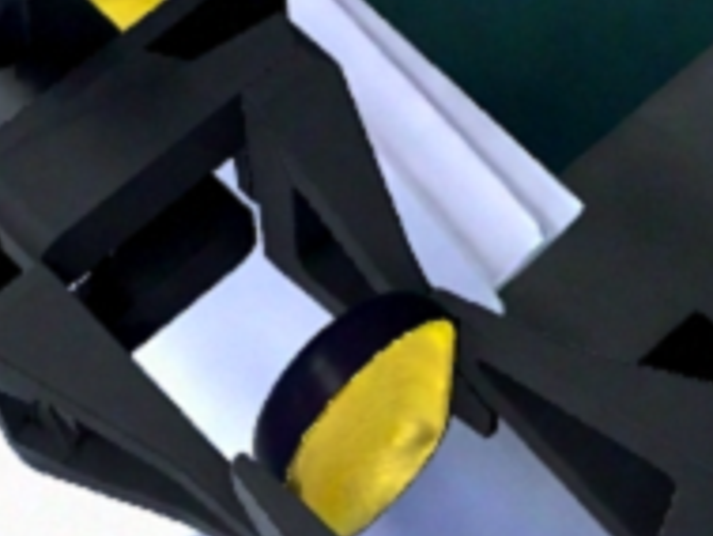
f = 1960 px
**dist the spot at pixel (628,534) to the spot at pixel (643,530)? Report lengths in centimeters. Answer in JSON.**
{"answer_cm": 0.3}

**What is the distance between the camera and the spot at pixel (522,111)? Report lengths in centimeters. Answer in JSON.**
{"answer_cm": 154.0}

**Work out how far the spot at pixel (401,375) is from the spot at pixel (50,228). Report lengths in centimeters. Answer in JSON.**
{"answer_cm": 7.4}

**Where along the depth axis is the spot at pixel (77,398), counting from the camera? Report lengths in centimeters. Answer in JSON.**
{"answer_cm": 36.1}

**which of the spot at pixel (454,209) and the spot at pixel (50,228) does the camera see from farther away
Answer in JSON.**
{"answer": "spot at pixel (454,209)"}

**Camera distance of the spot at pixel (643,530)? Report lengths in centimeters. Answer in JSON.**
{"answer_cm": 37.1}

